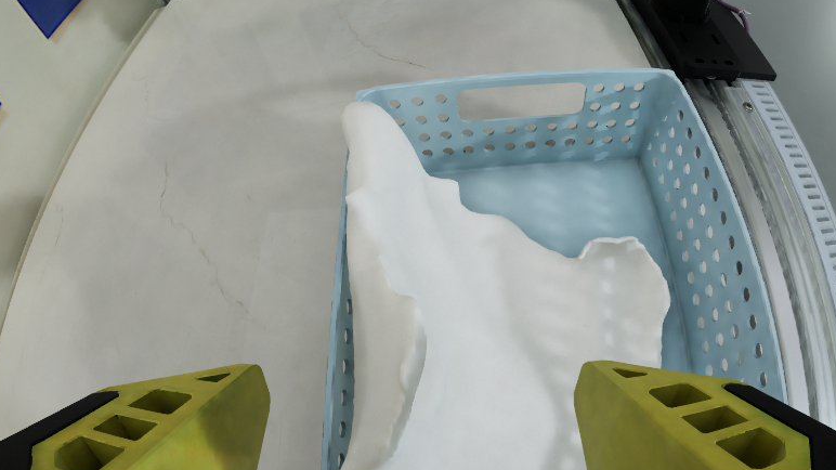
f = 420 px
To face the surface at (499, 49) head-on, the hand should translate 7.9cm to the right and 8.2cm up.
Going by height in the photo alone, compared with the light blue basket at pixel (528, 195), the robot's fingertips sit lower.
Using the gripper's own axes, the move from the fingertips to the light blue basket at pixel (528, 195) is 8.0cm to the right, 2.2cm down and 20.5cm forward.
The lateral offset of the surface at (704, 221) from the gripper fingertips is 16.8cm to the right.
